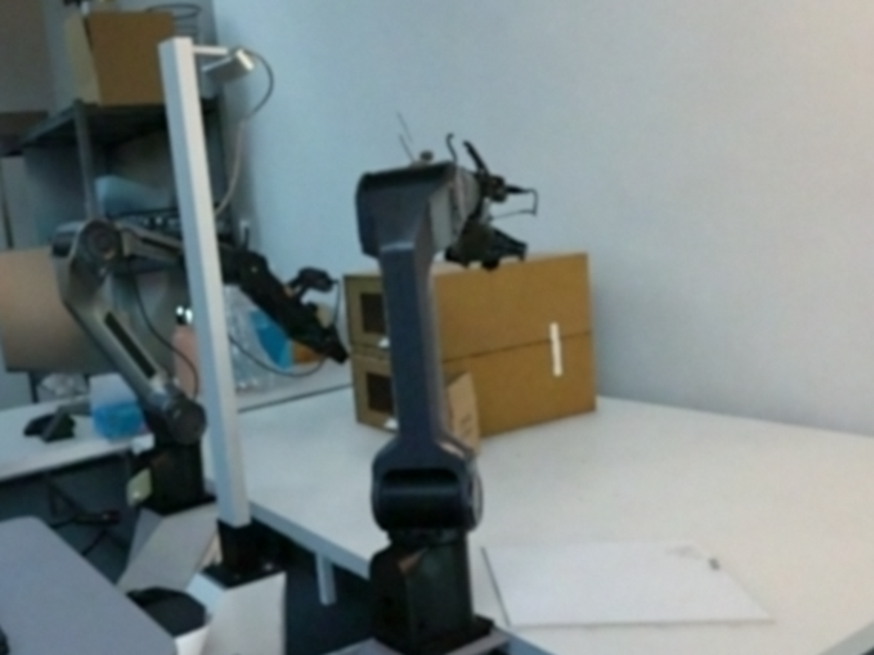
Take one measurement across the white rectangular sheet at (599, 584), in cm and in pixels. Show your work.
Physical size ≈ 23.7 cm
Endpoints: (493, 587), (737, 582)
Size in pixels = √((737 - 493)² + (587 - 582)²) = 244 px
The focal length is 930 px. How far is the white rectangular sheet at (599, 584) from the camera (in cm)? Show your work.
Depth = focal length · physical size / size in pixels = 930 · 23.7 / 244 = 90.3 cm
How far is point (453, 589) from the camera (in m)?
0.85
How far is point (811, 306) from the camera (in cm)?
140.5
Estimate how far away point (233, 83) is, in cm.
282.4
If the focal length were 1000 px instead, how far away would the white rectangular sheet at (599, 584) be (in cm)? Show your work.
Depth = focal length · physical size / size in pixels = 1000 · 23.7 / 244 = 97.1 cm
